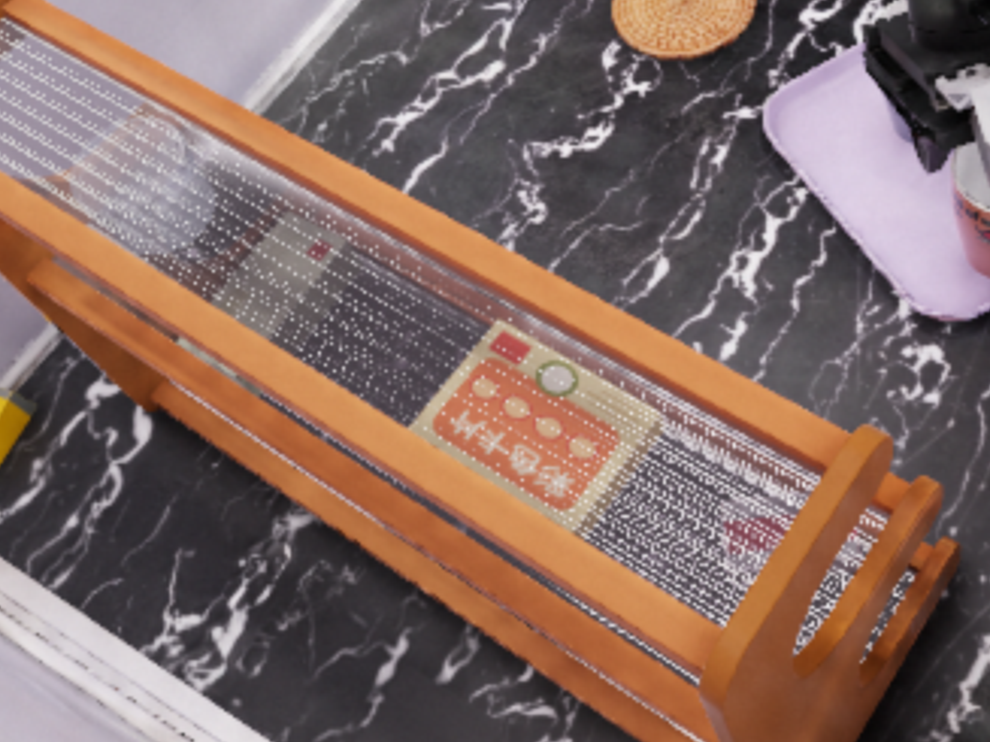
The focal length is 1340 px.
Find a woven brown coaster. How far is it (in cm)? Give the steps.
Pixel: (676, 22)
Edge pixels: (612, 4), (756, 4)
Size in pixels = 756 - 612 = 144 px
True size ~ 10.9 cm
Depth = focal length * true size / size in pixels = 1340 * 10.9 / 144 = 101.4 cm
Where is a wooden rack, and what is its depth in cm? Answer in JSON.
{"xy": [582, 510], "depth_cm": 47.5}
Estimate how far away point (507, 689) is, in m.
0.744
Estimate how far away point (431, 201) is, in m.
0.936
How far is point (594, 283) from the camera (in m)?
0.880
